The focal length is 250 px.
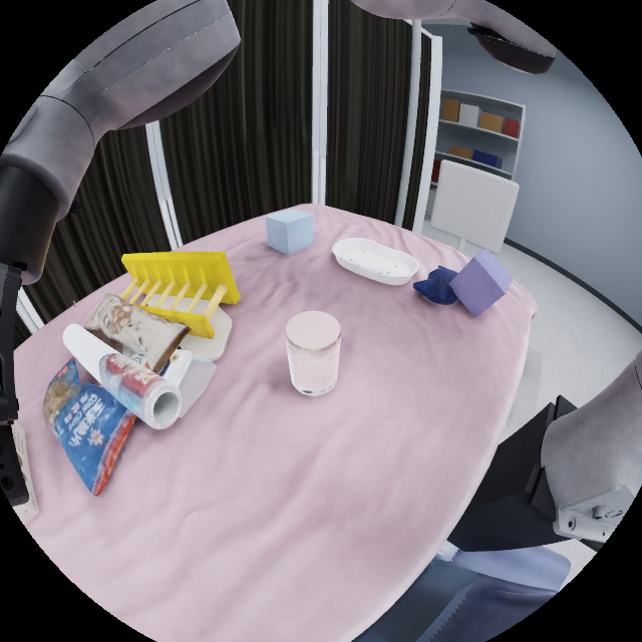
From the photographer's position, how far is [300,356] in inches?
8.17

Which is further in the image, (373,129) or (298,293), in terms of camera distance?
(373,129)

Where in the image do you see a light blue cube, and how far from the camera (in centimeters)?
(291, 222), 43.9 centimeters

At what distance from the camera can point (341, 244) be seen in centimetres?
48.2

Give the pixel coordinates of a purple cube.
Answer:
[467,287]

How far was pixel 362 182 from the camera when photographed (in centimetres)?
104.0

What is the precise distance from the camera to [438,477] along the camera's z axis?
0.586ft

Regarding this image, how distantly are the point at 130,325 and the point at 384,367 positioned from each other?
0.317m

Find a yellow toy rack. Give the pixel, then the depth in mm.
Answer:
(159,269), 322 mm

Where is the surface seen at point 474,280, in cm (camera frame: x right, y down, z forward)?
(22.9, -6.0, 31.8)

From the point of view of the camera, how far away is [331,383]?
0.245m

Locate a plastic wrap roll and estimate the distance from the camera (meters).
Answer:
[115, 378], 0.180 meters

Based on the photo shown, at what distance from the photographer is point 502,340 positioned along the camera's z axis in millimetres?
306

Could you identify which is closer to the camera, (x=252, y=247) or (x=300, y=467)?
(x=300, y=467)

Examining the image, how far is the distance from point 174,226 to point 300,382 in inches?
37.95

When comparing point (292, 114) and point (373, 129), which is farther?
point (373, 129)

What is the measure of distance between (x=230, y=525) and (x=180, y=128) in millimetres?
1087

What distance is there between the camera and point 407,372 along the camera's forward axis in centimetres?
27.1

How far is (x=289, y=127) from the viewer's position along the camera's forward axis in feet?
2.430

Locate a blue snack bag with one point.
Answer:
(81, 414)

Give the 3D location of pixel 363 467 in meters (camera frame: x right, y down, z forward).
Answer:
(0.038, 0.131, 0.192)

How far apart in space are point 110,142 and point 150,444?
2.996 feet
